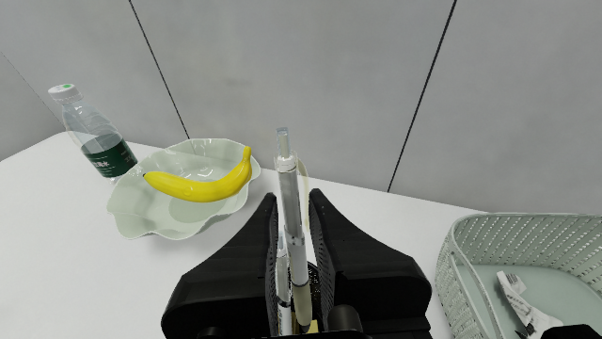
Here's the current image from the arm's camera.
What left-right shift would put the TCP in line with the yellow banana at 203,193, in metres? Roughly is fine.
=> Left 0.14 m
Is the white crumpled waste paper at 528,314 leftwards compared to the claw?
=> No
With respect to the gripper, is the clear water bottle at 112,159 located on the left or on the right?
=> Left
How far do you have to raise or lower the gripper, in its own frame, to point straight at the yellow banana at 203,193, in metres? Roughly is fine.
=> Down 0.11 m
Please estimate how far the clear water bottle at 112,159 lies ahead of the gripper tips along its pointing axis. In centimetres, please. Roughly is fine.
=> 26 cm
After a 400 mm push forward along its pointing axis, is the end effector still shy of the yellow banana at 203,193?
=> No
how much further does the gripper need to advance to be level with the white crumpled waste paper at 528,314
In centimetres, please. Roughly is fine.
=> 2 cm
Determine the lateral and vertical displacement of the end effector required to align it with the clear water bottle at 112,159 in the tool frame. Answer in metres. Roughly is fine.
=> Left 0.30 m / down 0.08 m
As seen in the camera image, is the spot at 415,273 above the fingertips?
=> No
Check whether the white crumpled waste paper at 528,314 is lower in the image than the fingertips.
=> Yes
